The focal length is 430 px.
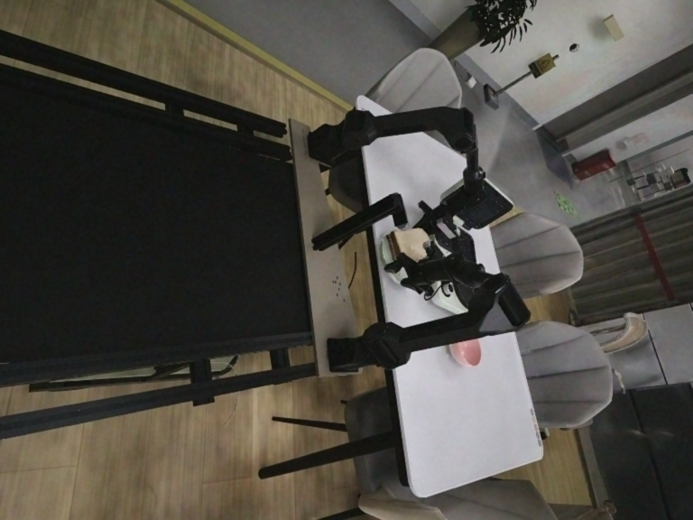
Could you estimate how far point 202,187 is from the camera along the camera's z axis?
0.953 m

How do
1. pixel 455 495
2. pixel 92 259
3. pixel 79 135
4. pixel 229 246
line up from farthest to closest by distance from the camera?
pixel 455 495
pixel 229 246
pixel 79 135
pixel 92 259

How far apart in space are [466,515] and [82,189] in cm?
140.5

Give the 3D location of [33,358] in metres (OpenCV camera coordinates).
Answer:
(-0.472, 0.149, 0.643)

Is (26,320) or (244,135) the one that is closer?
(26,320)

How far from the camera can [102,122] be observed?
0.841m

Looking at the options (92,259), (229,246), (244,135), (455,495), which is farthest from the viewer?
(455,495)

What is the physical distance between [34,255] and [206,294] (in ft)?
0.967

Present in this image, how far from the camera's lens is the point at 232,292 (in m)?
0.917

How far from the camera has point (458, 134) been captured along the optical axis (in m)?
1.065

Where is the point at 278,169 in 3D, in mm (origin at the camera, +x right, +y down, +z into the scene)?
(-182, -242, 1138)

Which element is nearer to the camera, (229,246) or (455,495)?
(229,246)

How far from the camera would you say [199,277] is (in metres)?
0.876

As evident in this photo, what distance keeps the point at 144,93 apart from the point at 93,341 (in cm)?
55.5

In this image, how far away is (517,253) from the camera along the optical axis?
7.720ft

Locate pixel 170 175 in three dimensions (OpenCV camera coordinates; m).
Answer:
(-0.374, -0.180, 0.908)

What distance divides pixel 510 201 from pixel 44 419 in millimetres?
1410

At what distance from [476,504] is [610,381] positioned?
945 millimetres

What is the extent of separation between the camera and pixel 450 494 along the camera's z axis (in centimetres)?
146.2

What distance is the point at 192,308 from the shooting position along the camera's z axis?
0.843 m

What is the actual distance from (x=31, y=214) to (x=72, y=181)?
96 mm

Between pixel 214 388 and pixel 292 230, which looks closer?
pixel 214 388

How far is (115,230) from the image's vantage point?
79.0 cm
